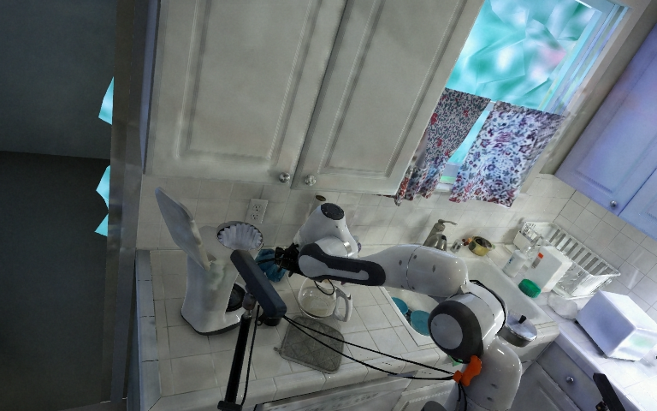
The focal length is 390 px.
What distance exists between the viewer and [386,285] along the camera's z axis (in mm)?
916

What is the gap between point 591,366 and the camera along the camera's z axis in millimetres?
1659

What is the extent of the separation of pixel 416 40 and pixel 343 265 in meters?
0.599

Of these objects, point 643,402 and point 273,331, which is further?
point 643,402

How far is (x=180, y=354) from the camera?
3.663ft

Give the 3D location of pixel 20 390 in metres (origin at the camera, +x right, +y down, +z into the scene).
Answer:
(-1.367, 0.821, 1.739)

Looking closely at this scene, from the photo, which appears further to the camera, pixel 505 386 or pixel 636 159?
pixel 636 159

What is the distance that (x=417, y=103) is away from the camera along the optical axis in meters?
1.123

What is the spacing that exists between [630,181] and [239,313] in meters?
1.861

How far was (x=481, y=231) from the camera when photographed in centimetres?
221.4

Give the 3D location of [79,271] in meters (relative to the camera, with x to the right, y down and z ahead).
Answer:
(-1.510, 0.396, 2.375)

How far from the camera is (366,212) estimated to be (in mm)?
1760

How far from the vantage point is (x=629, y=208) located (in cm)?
184.5

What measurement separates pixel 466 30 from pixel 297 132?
52.6 cm

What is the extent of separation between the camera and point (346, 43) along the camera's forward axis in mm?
934

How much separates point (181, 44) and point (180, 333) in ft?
2.670

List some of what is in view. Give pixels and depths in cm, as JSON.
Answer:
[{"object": "cabinet door", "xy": [404, 72], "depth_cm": 104.3}, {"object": "white coffee maker", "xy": [218, 309], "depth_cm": 115.0}, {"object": "floral curtain", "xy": [529, 132], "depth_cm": 177.9}]

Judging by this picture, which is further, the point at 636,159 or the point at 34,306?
the point at 34,306
